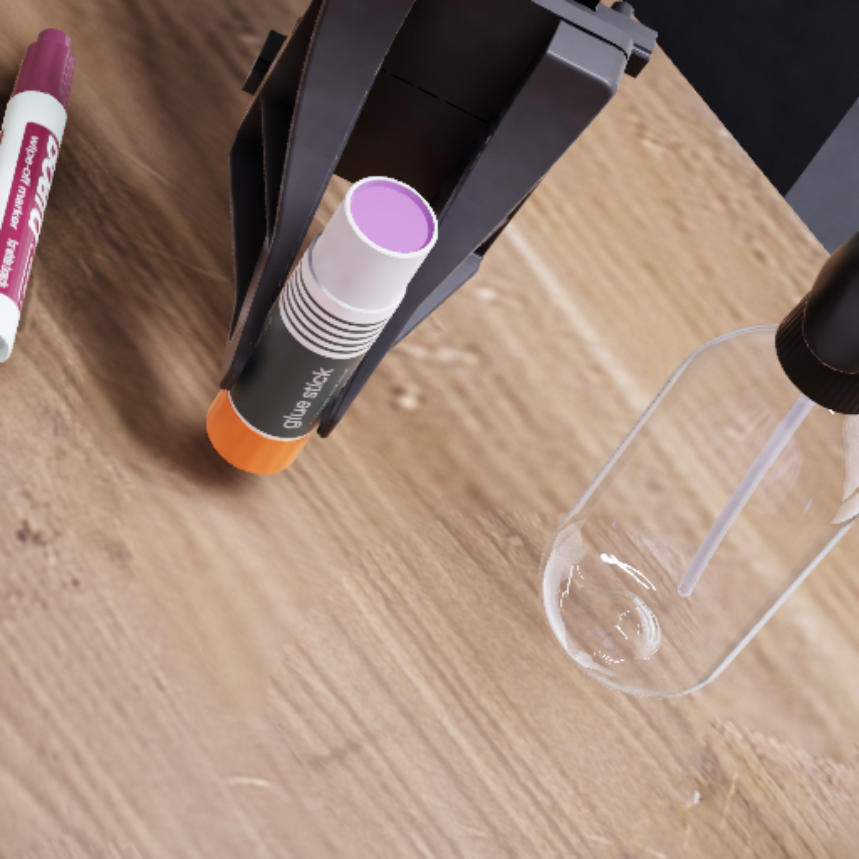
What's the minimum gripper opening that fits around the glue stick located at x=339, y=304 in cm?
2.7
Estimate the camera's range to the glue stick located at x=339, y=304. (Unit: cm)
68.1
distance camera the clear spray bottle located at x=683, y=495
(Unit: cm)
69.7
In the actual world, the clear spray bottle located at x=683, y=495 is how far from the glue stick located at x=339, y=304 in cm?
10.0
